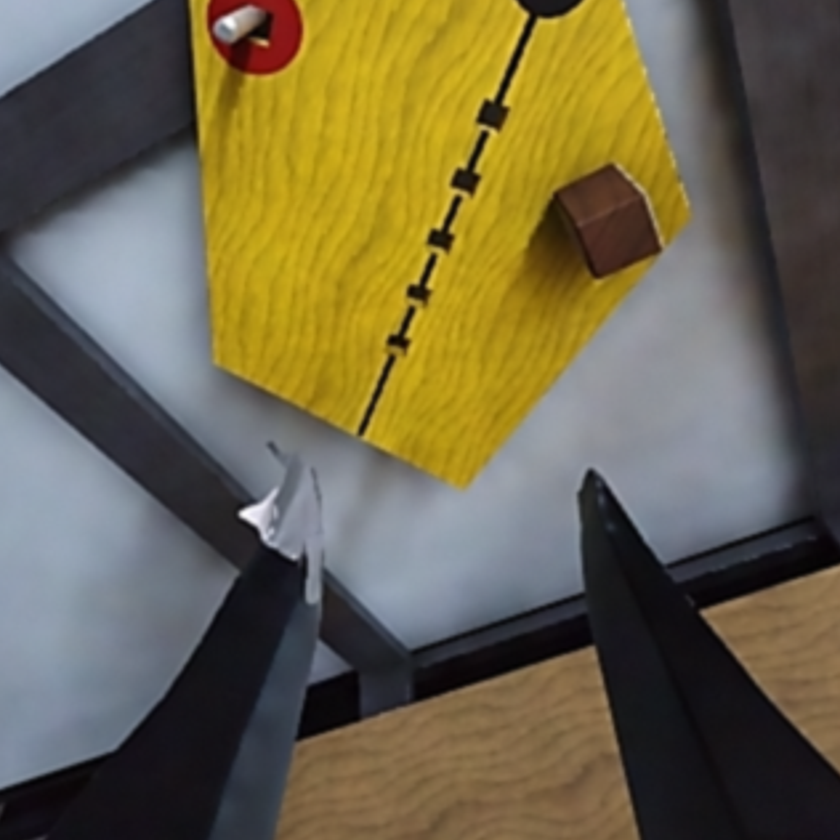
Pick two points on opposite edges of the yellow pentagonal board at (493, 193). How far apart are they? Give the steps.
Actual size: about 14.0 cm
Edges: (207, 251), (671, 158)
Size in the image = sqrt((671 - 207)^2 + (251 - 158)^2) = 473 px
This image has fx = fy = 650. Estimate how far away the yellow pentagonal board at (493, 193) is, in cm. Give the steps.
Depth = focal length * actual size / size in the image = 650 * 14.0 / 473 = 19.2 cm
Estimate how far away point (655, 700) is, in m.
0.09
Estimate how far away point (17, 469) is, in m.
0.28
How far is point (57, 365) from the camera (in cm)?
23.4
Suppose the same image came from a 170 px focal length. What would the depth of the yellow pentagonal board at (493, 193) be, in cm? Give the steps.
Depth = focal length * actual size / size in the image = 170 * 14.0 / 473 = 5.0 cm
